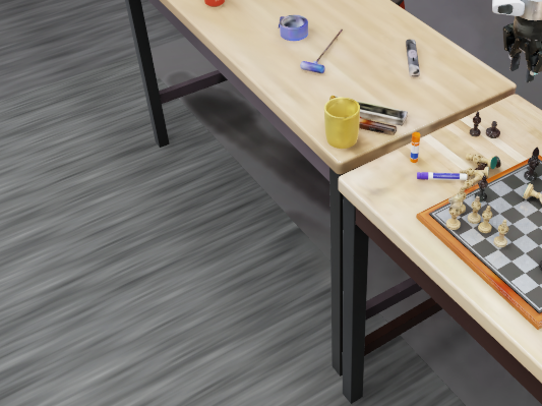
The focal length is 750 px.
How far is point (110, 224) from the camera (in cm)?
301.7
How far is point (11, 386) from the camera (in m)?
2.471
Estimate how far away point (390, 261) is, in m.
2.848
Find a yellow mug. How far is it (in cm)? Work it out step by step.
Location: (336, 122)
Edges: (342, 96), (342, 148)
Size in pixels = 148 - 96 = 52 px
Physical size ~ 12.7 cm
Distance = focal length * physical size / size in pixels = 750 * 12.7 / 52 = 183.2 cm
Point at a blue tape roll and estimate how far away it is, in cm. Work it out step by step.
Location: (296, 29)
Edges: (277, 27), (307, 27)
Size in pixels = 307 - 277 = 30 px
Physical size ~ 9.2 cm
Distance = focal length * physical size / size in pixels = 750 * 9.2 / 30 = 230.0 cm
